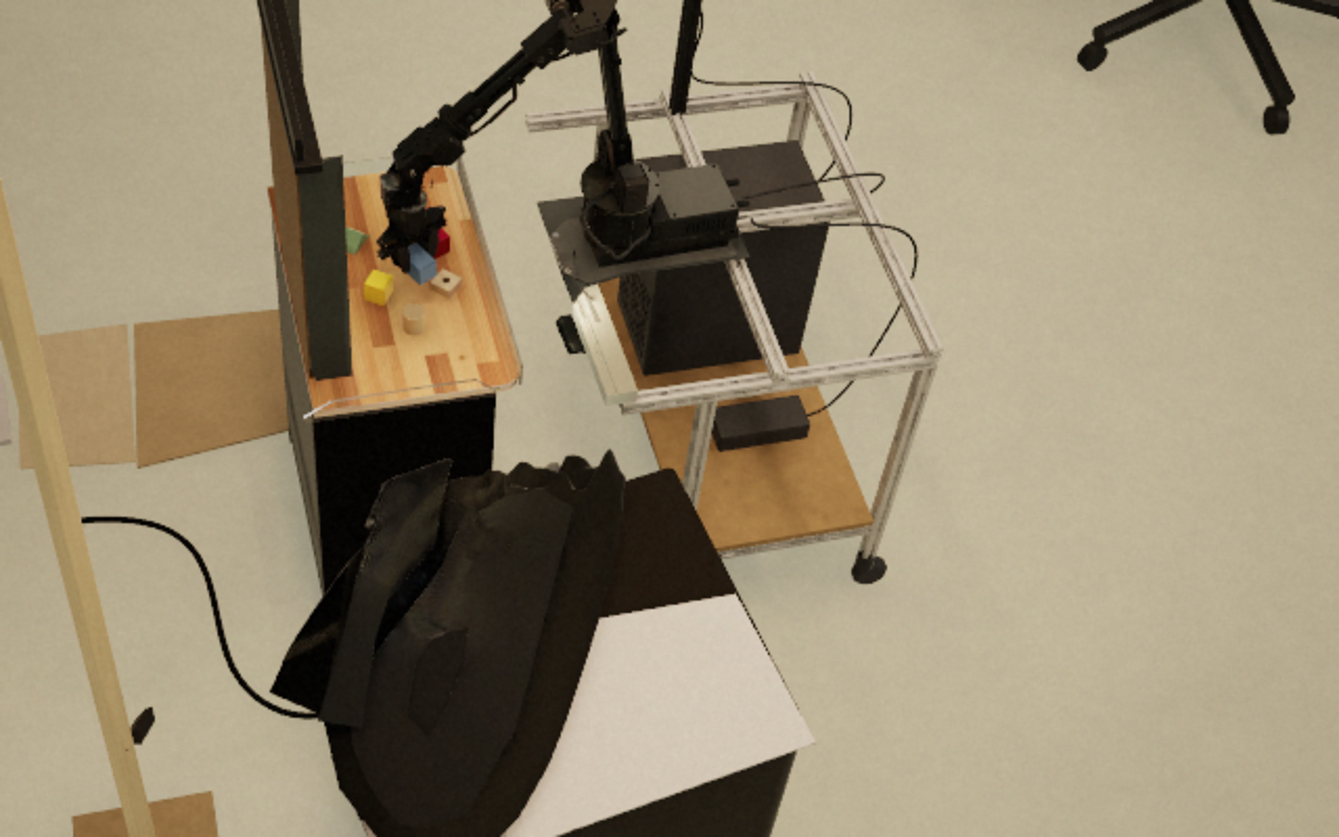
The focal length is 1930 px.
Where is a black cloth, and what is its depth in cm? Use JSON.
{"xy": [450, 683], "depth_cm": 210.4}
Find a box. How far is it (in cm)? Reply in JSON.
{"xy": [666, 647], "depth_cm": 221.3}
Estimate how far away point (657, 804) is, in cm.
212.5
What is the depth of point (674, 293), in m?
2.752
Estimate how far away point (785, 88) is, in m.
2.799
